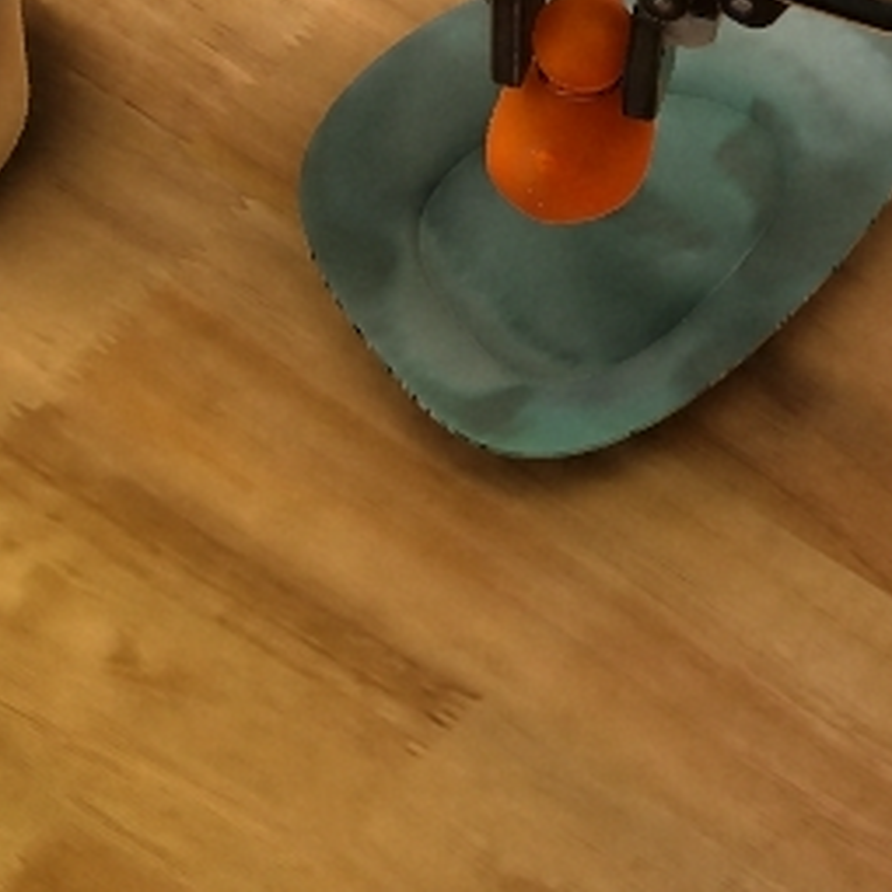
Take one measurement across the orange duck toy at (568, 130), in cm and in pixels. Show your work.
Physical size ≈ 5.0 cm
Edges: (539, 11), (590, 220)
Size in the image = √((590 − 539)² + (220 − 11)²) = 215 px
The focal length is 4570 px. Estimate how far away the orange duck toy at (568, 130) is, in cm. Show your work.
Depth = focal length × physical size / size in the image = 4570 × 5.0 / 215 = 106.3 cm
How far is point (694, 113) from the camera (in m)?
1.12
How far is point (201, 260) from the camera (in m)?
1.10
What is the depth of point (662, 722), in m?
1.01
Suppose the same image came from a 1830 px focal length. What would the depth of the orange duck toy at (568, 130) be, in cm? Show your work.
Depth = focal length × physical size / size in the image = 1830 × 5.0 / 215 = 42.6 cm
